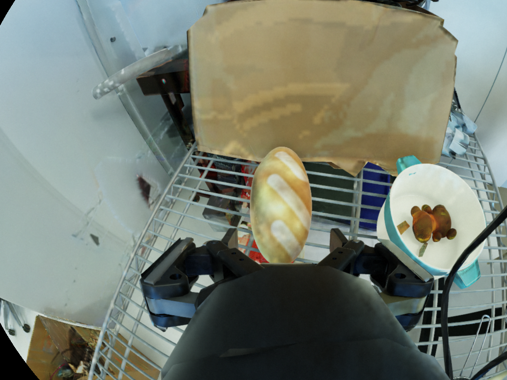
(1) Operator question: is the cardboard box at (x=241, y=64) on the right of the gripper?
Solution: no
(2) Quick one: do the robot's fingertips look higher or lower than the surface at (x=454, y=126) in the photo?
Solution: lower
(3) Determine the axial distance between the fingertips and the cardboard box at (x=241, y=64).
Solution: 78 millimetres
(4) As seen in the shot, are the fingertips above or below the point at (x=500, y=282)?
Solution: above
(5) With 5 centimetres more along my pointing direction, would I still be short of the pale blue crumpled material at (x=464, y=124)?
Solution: yes
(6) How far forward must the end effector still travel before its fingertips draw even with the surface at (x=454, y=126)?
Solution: 131 millimetres
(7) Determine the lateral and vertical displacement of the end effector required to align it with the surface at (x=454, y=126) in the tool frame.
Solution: right by 336 millimetres; up by 141 millimetres
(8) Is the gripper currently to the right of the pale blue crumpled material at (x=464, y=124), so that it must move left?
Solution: no
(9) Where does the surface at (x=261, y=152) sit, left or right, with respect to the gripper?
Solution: left
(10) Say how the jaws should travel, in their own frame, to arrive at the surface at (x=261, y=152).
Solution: left by 27 millimetres; up by 79 millimetres; forward by 111 millimetres
